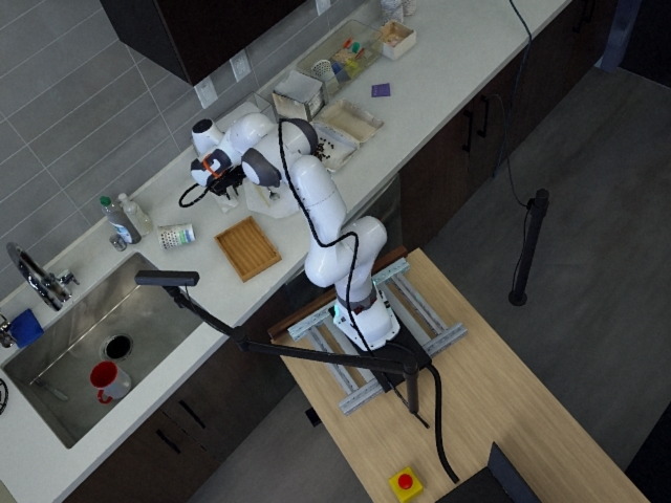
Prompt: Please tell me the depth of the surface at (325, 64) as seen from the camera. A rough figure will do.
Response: about 2.4 meters

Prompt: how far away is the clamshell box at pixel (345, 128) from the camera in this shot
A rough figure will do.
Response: about 2.3 meters

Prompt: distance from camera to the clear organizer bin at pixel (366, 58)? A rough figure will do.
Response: about 2.5 meters

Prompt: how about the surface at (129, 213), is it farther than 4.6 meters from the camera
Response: no

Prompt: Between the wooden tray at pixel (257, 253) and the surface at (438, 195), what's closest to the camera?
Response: the wooden tray at pixel (257, 253)

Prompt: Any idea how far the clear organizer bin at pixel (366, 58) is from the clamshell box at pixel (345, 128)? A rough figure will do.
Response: about 0.3 meters

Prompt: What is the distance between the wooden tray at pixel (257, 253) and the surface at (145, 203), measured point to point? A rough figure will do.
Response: about 0.5 meters

